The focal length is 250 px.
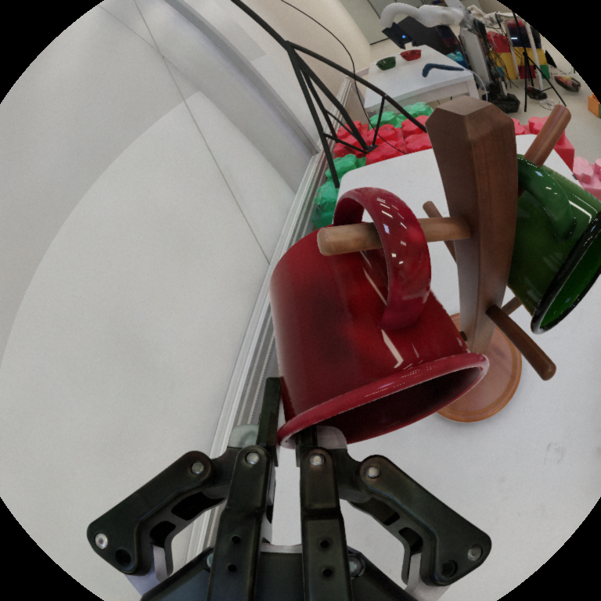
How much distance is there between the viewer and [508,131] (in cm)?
4.3

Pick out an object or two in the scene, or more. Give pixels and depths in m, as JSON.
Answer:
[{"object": "brown wooden mug stand", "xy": [473, 168], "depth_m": 0.053}, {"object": "red mug", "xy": [368, 368], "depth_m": 0.070}]

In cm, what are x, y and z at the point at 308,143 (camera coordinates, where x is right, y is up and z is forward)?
(3.4, 65.6, 89.2)

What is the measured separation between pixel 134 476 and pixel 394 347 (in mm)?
554

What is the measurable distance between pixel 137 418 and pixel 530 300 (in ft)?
1.830

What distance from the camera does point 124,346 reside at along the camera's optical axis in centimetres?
36.8

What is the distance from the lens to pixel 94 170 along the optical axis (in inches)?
12.17

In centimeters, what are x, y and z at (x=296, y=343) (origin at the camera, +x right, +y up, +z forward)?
(-0.1, -1.6, 9.4)

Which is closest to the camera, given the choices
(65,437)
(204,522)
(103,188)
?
(65,437)

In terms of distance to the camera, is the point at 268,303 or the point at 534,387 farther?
the point at 268,303

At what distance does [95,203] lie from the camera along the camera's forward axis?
321 mm

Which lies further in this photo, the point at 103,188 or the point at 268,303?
the point at 268,303

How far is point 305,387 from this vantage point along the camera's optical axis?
0.267ft

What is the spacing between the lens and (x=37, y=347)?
0.755ft

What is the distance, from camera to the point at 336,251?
78 millimetres

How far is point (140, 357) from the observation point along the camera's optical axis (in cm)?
39.1

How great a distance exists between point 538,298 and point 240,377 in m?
0.558

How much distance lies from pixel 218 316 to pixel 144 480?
41.3 cm
